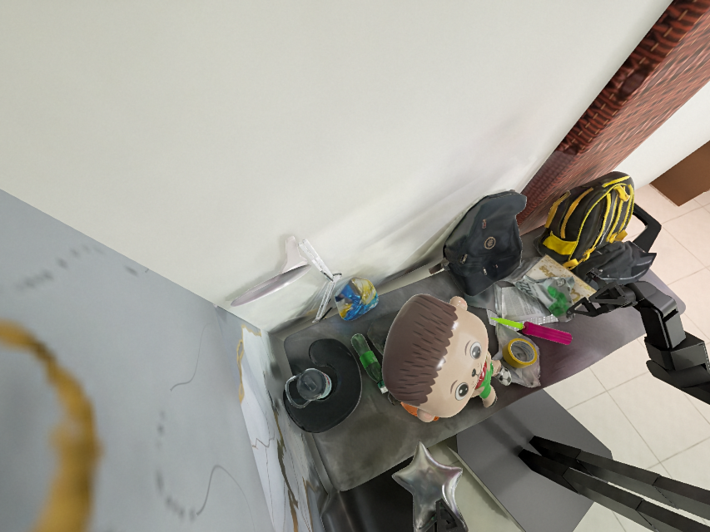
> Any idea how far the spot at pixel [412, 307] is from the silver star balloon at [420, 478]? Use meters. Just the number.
0.488
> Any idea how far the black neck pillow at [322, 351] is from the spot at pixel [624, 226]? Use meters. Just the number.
1.344
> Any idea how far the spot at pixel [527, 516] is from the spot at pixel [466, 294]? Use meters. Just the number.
1.180
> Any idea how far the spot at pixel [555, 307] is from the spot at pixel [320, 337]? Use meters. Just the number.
0.967
